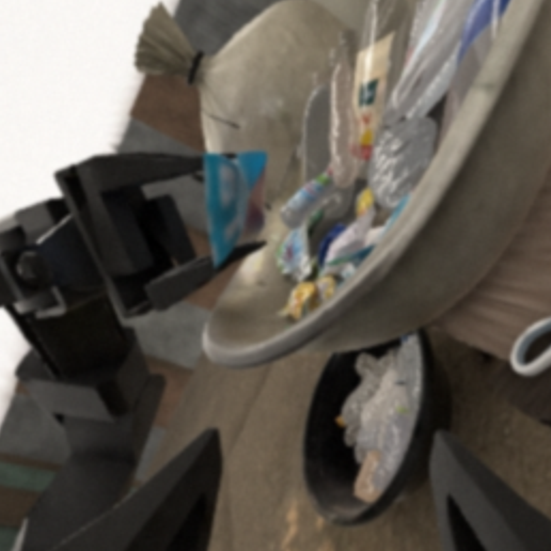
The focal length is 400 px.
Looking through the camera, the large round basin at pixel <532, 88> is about 20.6 cm away.
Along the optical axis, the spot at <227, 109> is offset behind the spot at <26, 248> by 55.4 cm.
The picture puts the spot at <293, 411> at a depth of 183.0 cm.
